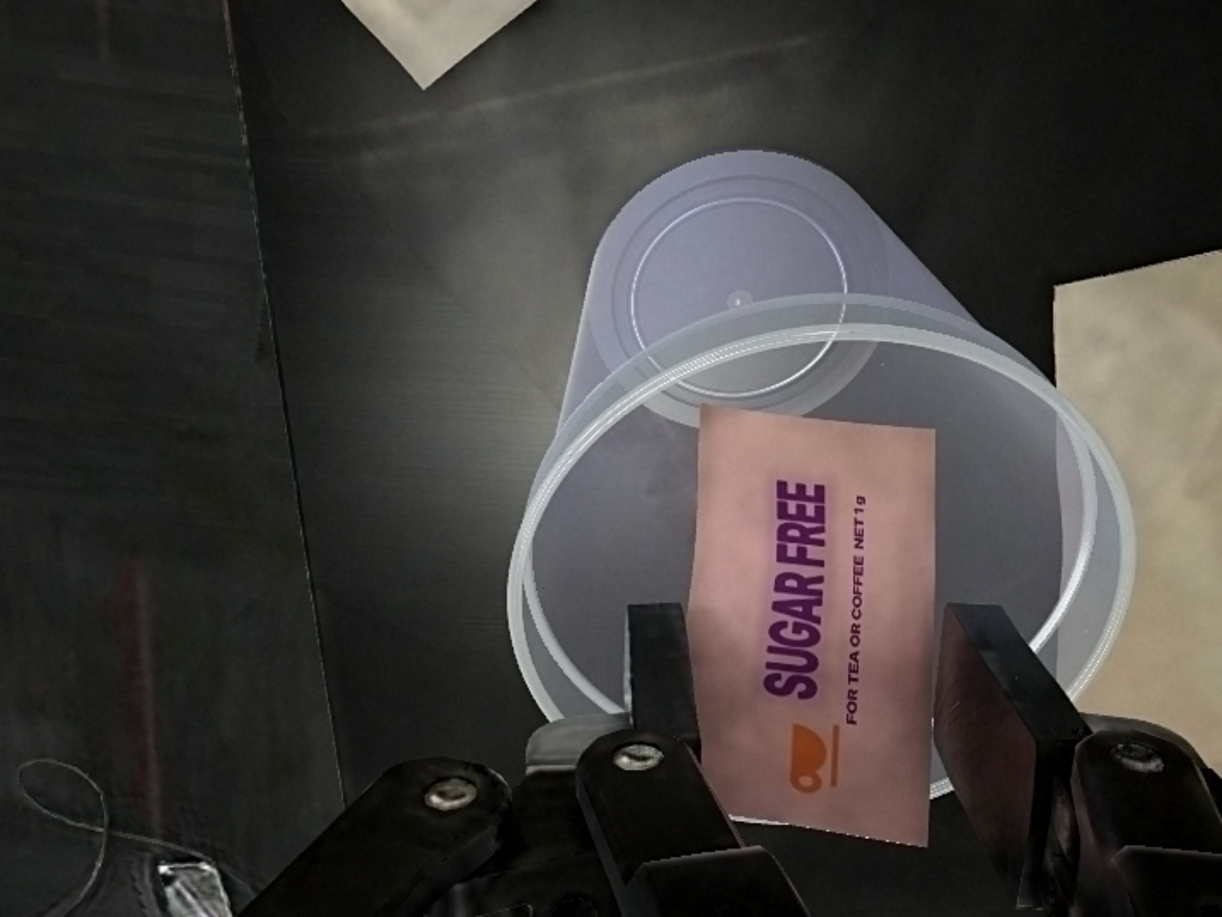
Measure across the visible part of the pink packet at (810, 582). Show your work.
True size ≈ 6.0 cm
Edge pixels: (806, 826), (814, 418)
Size in pixels = sqrt((814 - 806)^2 + (826 - 418)^2) = 408 px
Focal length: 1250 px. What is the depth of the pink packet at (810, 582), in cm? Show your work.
Distance from the camera = focal length * true size / size in pixels = 1250 * 6.0 / 408 = 18.4 cm
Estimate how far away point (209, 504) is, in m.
1.504
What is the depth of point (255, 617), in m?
1.598
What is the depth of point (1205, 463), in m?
0.302
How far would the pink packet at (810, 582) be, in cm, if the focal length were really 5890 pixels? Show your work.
Distance from the camera = focal length * true size / size in pixels = 5890 * 6.0 / 408 = 86.6 cm
